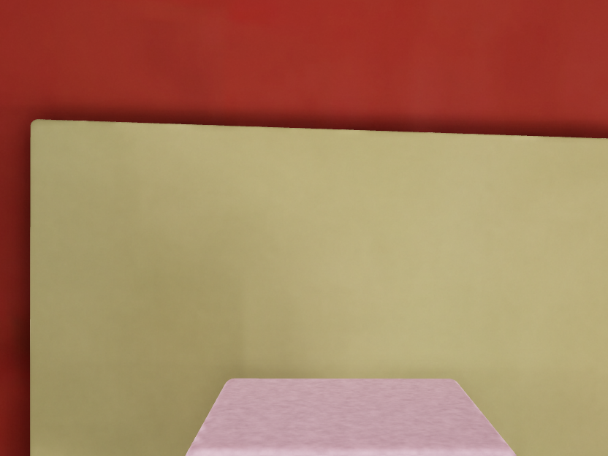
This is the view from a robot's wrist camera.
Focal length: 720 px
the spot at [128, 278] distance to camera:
22 cm.
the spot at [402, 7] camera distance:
24 cm.
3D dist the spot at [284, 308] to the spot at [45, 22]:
12 cm.
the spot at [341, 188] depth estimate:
22 cm.
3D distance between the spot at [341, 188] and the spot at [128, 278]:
7 cm.
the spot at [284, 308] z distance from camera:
22 cm.
